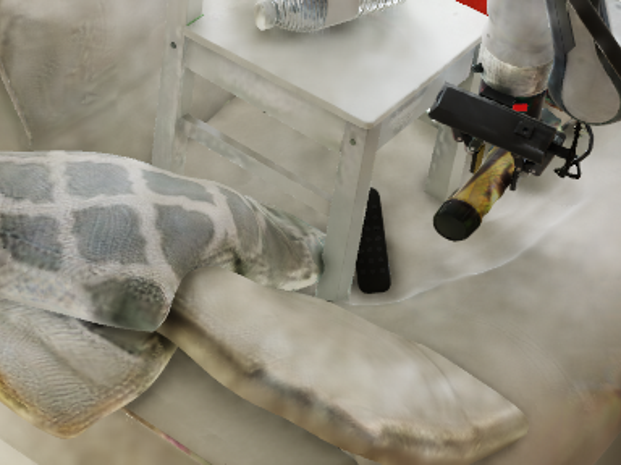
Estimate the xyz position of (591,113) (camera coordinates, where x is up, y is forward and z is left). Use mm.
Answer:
(123, 2161, -289)

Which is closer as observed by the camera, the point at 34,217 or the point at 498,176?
the point at 34,217

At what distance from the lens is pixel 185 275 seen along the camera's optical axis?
2239 mm

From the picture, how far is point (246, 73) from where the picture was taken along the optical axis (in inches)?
94.90

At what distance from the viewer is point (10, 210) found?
2.264 meters

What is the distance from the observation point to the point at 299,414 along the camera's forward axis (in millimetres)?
2106

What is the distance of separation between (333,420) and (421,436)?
135 millimetres

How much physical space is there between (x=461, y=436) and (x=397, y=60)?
17.84 inches

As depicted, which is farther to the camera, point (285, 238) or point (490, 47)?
point (285, 238)

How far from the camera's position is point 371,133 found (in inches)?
92.34

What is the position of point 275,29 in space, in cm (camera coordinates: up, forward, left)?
(23.6, 244.1, 4.0)

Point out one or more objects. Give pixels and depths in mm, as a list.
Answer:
- beige cushion [382, 397]: 2141 mm

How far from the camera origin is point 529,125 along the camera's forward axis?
2.260m

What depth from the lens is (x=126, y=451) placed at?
2.309 m

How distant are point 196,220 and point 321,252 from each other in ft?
0.856

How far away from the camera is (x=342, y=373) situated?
2137mm

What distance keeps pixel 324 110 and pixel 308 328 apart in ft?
0.947
